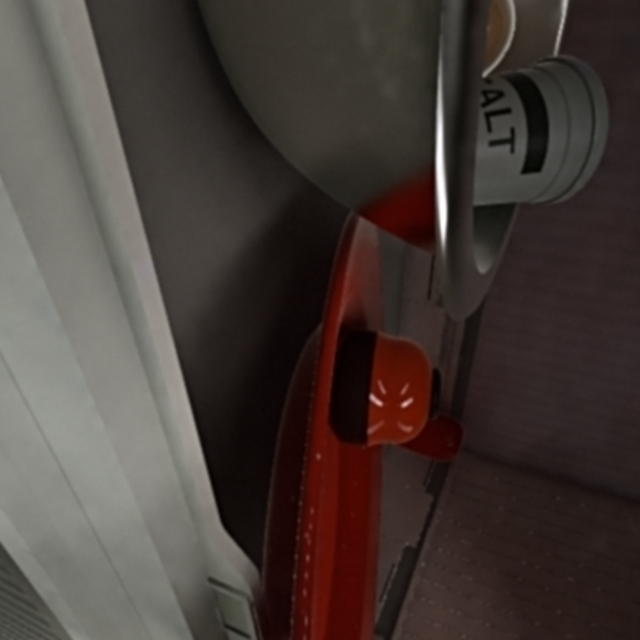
[INFO] camera range to the red plate at pixel (323, 505): 9.4 inches
[INFO] farther from camera (the small orange toy at pixel (366, 372) vs the point at (632, 499)): the point at (632, 499)
[INFO] the point at (366, 339) depth (from camera): 8.9 inches
[INFO] distance from the red plate at pixel (323, 505) to the point at (267, 544): 4.2 inches
[INFO] depth of the point at (267, 544): 5.4 inches
